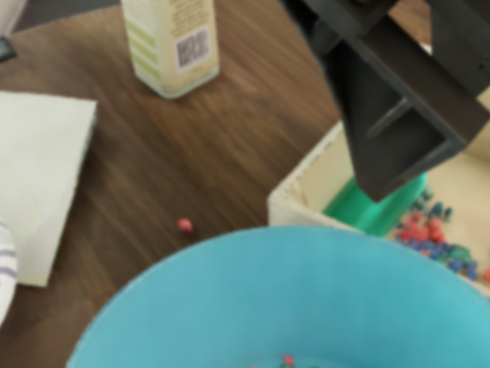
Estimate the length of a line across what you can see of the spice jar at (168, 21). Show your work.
True span ≈ 5.3 cm
Endpoints: (127, 27), (214, 15)
Span in pixels = sqrt((214 - 127)^2 + (27 - 15)^2) = 88 px
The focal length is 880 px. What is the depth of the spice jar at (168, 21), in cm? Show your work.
Distance = focal length * true span / span in pixels = 880 * 5.3 / 88 = 53.0 cm
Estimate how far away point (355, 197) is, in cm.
42.4
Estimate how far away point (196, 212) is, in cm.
47.5
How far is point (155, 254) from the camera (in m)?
0.46
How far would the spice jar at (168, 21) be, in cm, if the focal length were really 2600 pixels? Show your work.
Distance = focal length * true span / span in pixels = 2600 * 5.3 / 88 = 156.6 cm
